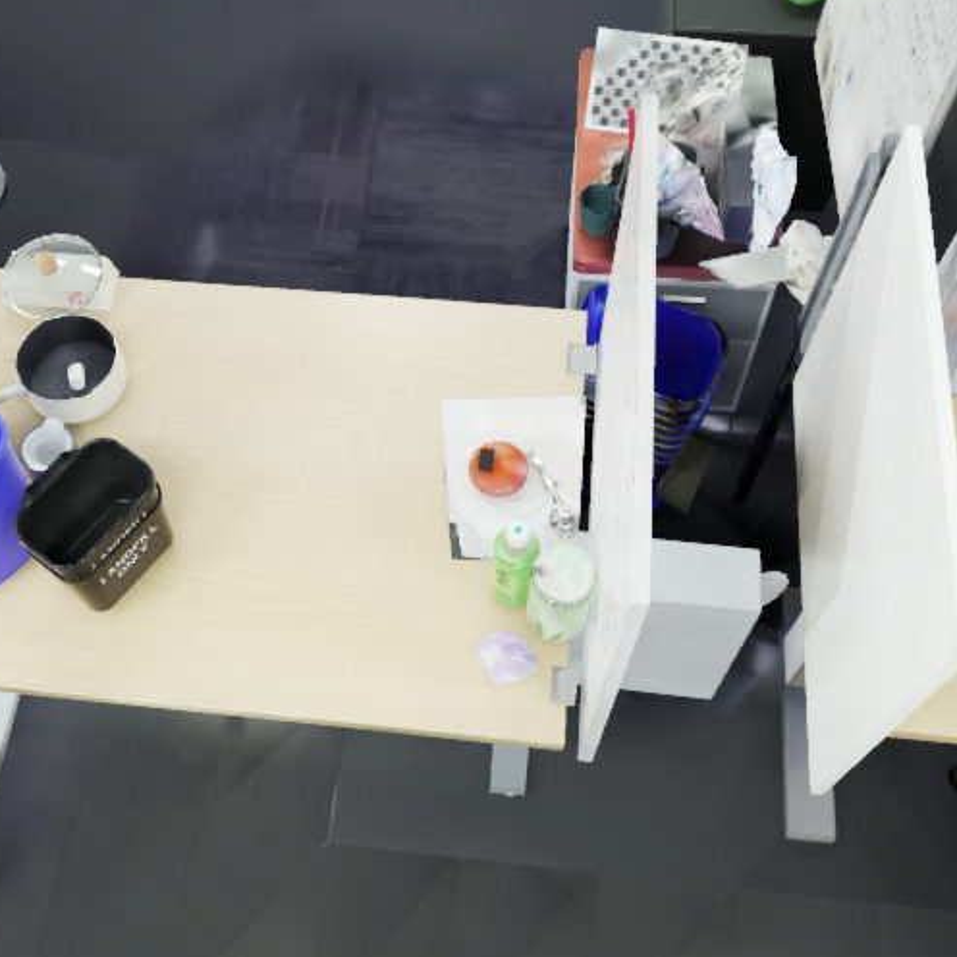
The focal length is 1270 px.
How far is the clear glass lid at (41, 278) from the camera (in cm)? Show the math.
Physical span ≈ 16.8 cm
Edges: (2, 287), (102, 265)
Span in the image = sqrt((102 - 2)^2 + (287 - 265)^2) = 102 px
Distance from the camera = focal length * physical span / span in the image = 1270 * 16.8 / 102 = 209.2 cm
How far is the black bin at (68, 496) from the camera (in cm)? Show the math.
Physical span ≈ 21.0 cm
Edges: (34, 553), (134, 453)
Span in the image = sqrt((134 - 34)^2 + (553 - 453)^2) = 141 px
Distance from the camera = focal length * physical span / span in the image = 1270 * 21.0 / 141 = 189.1 cm
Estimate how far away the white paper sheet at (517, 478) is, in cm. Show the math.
Physical span ≈ 21.2 cm
Edges: (444, 481), (580, 476)
Span in the image = sqrt((580 - 444)^2 + (481 - 476)^2) = 136 px
Distance from the camera = focal length * physical span / span in the image = 1270 * 21.2 / 136 = 198.0 cm
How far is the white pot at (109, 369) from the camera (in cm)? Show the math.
Physical span ≈ 17.8 cm
Edges: (19, 343), (107, 410)
Span in the image = sqrt((107 - 19)^2 + (410 - 343)^2) = 111 px
Distance from the camera = focal length * physical span / span in the image = 1270 * 17.8 / 111 = 203.7 cm
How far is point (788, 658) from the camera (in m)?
2.517
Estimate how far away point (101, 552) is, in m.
1.743
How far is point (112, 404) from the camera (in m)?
2.055
